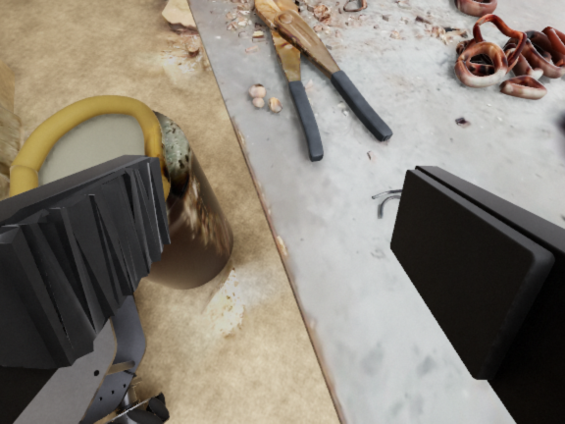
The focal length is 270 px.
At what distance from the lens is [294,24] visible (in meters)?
0.260

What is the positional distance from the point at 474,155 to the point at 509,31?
13.1 cm

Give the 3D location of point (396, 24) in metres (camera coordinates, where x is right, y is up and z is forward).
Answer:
(0.124, 0.202, 0.283)

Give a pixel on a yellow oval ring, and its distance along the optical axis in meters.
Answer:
(116, 104), 0.613 meters

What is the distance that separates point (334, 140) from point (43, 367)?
21.3 cm

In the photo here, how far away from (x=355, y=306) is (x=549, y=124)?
0.246 meters

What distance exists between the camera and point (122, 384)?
772mm

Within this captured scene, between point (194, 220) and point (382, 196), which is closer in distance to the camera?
point (382, 196)

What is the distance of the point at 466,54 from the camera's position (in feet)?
0.792

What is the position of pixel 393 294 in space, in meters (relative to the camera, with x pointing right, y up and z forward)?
(0.074, -0.055, 0.174)

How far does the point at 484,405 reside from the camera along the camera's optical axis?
15.0cm

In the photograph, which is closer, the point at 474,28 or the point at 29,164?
the point at 474,28

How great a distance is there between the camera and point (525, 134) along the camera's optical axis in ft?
0.740

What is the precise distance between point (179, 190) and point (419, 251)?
21.89 inches

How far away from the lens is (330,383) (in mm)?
155

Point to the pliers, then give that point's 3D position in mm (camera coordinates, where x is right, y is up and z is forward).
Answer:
[310,45], at (27, 155, 250)

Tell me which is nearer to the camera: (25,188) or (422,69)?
(422,69)

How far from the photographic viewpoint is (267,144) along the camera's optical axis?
0.727 ft

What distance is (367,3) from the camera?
0.297m
